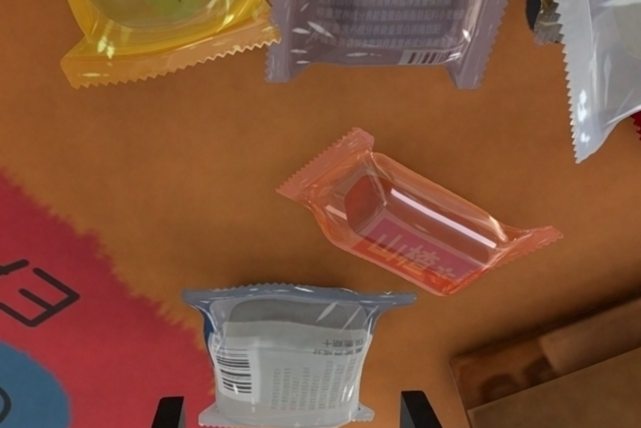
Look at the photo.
Q: how much left or right till im lined up with the surface at (186, 405)
A: Left: 4.2 cm
Q: How far left or right should I steer the arm to line up with the surface at (137, 267)?
A: Left: 5.2 cm
Q: Tell me whether the jaws would still fall short of the surface at (137, 267) once pushed 1 cm along their axis. Reply YES or NO.
A: YES
Q: Tell me the along-axis distance from the gripper's tips to the surface at (186, 405).
A: 5.1 cm
